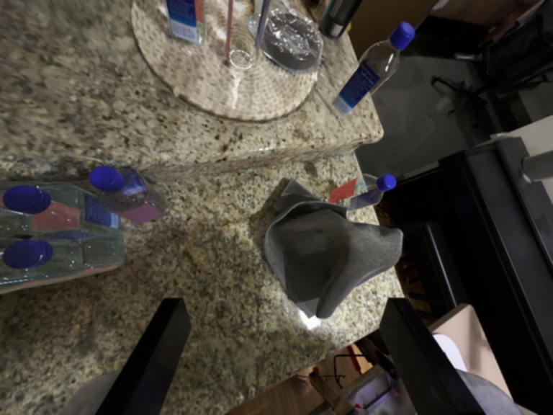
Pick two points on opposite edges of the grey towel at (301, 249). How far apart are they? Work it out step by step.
Real size ≈ 23.1 cm
Edge pixels: (265, 232), (367, 280)
Size in the image = √((367 − 265)² + (280 − 232)²) = 113 px
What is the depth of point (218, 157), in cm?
36.7
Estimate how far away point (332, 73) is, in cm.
49.1
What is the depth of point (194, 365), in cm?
38.1
